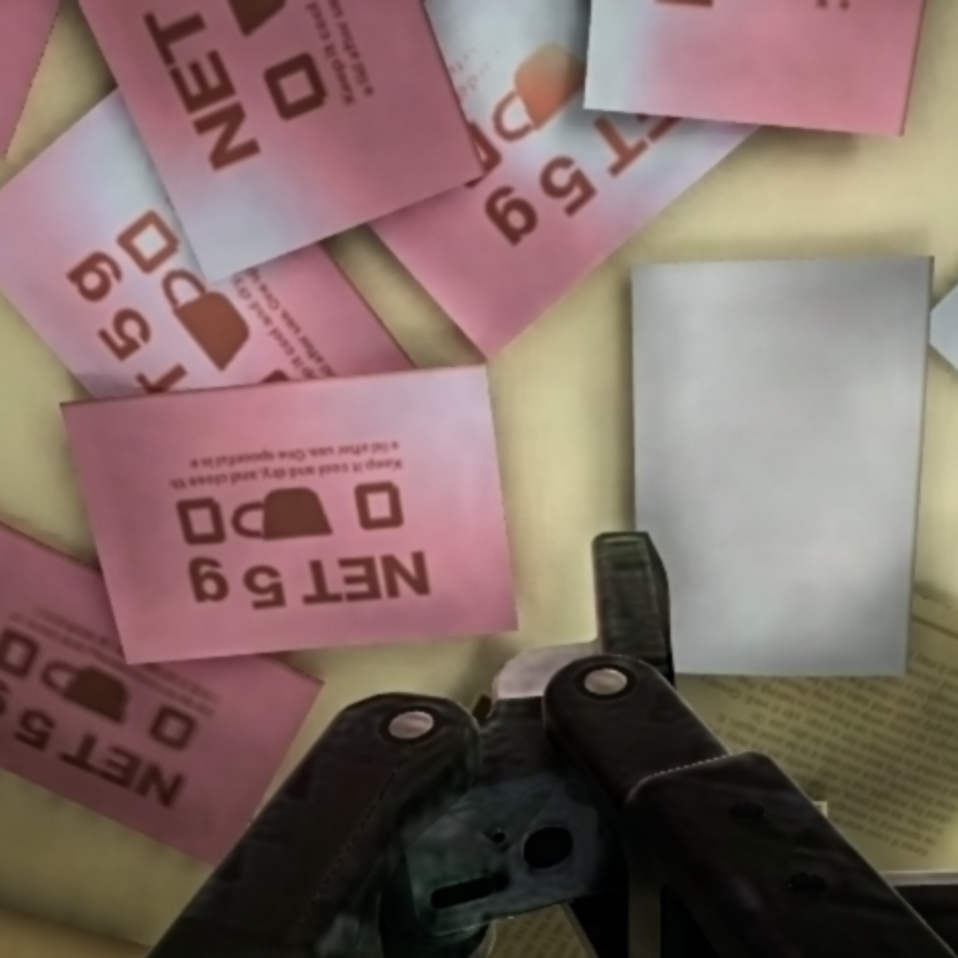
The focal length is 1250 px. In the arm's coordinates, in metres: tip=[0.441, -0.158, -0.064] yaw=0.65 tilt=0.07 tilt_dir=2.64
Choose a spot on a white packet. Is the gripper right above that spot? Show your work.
White packet: at (754, 532)
Spot straight below the gripper: (817, 563)
Gap right in the picture ≈ -0.009 m
Gap up in the picture ≈ 0.004 m
Picture right, in the arm's axes = (cos(yaw), sin(yaw)) = (cos(0.65), sin(0.65)) = (0.796, 0.605)
Picture up, in the arm's axes = (-sin(yaw), cos(yaw)) = (-0.605, 0.796)
Move = gap right · picture right + gap up · picture up = -0.009 · (0.796, 0.605) + 0.004 · (-0.605, 0.796) = (-0.010, -0.002) m
Target = tip + move = (0.441, -0.158) + (-0.010, -0.002) = (0.431, -0.160) m
Length of the move = √((-0.010)² + (-0.002)²) = 0.010 m
Lined up (within 0.02 m)? 0.010 < 0.02, so yes
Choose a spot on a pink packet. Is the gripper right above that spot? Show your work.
Pink packet: at (177, 524)
Spot straight below the gripper: (817, 563)
Gap right in the picture ≈ -0.090 m
Gap up in the picture ≈ 0.008 m
Picture right, in the arm's axes = (cos(yaw), sin(yaw)) = (cos(0.65), sin(0.65)) = (0.796, 0.605)
Picture up, in the arm's axes = (-sin(yaw), cos(yaw)) = (-0.605, 0.796)
Move = gap right · picture right + gap up · picture up = -0.090 · (0.796, 0.605) + 0.008 · (-0.605, 0.796) = (-0.076, -0.048) m
Target = tip + move = (0.441, -0.158) + (-0.076, -0.048) = (0.365, -0.206) m
Length of the move = √((-0.076)² + (-0.048)²) = 0.090 m
Lined up (within 0.02 m)? 0.090 ≥ 0.02, so no
